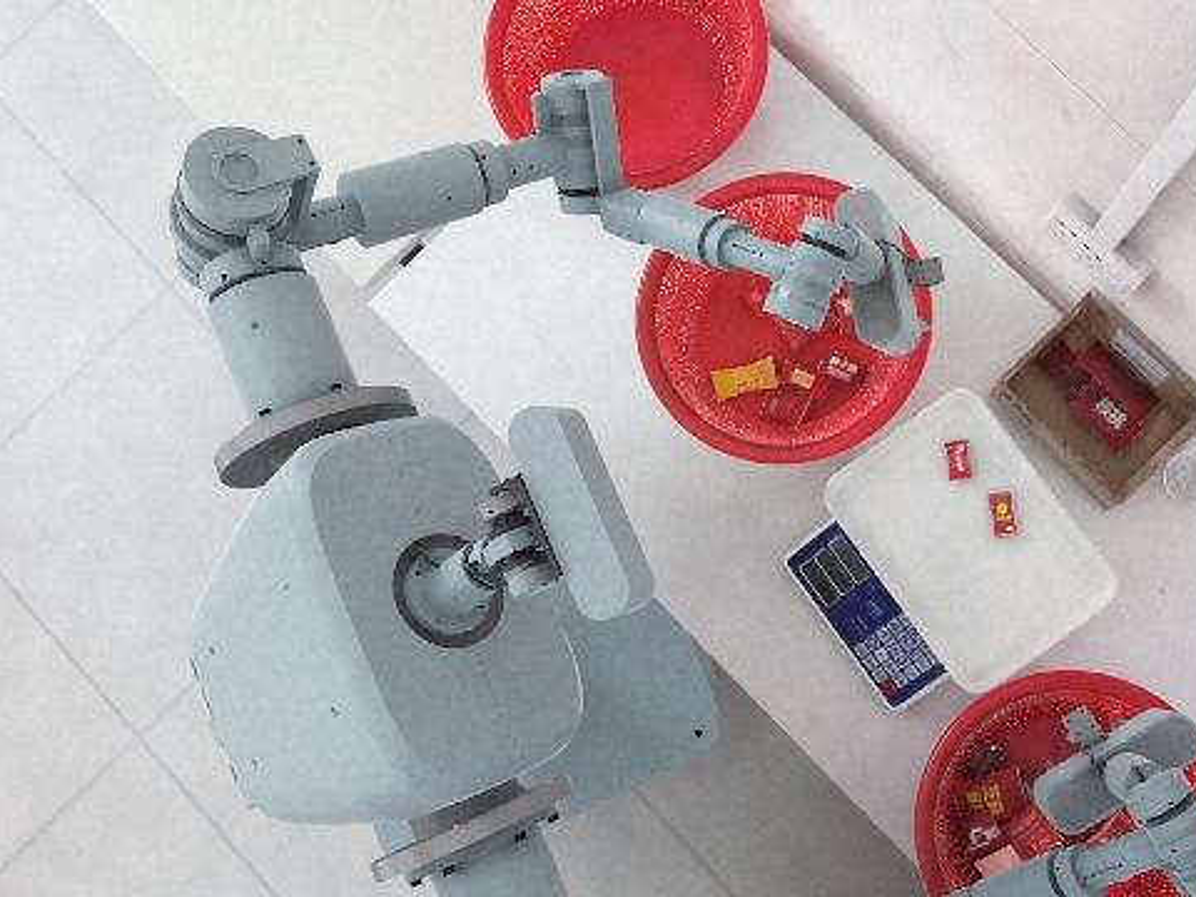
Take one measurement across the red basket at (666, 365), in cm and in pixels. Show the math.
Real size: about 31.9 cm
Edge pixels: (635, 329), (894, 414)
Size in pixels = sqrt((894 - 635)^2 + (414 - 329)^2) = 273 px
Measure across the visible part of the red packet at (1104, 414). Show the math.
Real size: about 8.2 cm
Edge pixels: (1081, 392), (1130, 439)
Size in pixels = sqrt((1130 - 1081)^2 + (439 - 392)^2) = 68 px
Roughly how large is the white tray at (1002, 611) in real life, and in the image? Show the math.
Real size: about 30.1 cm
Edge pixels: (892, 433), (1050, 647)
Size in pixels = sqrt((1050 - 892)^2 + (647 - 433)^2) = 266 px
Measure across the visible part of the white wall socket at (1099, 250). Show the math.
Real size: about 12.1 cm
Edge pixels: (1053, 207), (1138, 286)
Size in pixels = sqrt((1138 - 1053)^2 + (286 - 207)^2) = 116 px
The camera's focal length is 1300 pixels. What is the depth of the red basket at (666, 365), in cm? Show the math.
Depth = focal length * real size / size in pixels = 1300 * 31.9 / 273 = 151.9 cm
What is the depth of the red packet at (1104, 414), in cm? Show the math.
Depth = focal length * real size / size in pixels = 1300 * 8.2 / 68 = 156.8 cm
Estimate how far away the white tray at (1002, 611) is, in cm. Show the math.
Depth = focal length * real size / size in pixels = 1300 * 30.1 / 266 = 147.1 cm
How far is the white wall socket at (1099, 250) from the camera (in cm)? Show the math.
Depth = focal length * real size / size in pixels = 1300 * 12.1 / 116 = 135.6 cm
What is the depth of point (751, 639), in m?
1.601
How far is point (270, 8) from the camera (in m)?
1.740
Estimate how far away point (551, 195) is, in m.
1.690
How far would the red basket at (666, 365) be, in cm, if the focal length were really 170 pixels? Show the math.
Depth = focal length * real size / size in pixels = 170 * 31.9 / 273 = 19.9 cm
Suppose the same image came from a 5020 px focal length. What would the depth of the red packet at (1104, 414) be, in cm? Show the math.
Depth = focal length * real size / size in pixels = 5020 * 8.2 / 68 = 605.4 cm
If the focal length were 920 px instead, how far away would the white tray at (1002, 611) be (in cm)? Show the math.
Depth = focal length * real size / size in pixels = 920 * 30.1 / 266 = 104.1 cm
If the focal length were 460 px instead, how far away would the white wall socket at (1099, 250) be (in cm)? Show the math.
Depth = focal length * real size / size in pixels = 460 * 12.1 / 116 = 48.0 cm
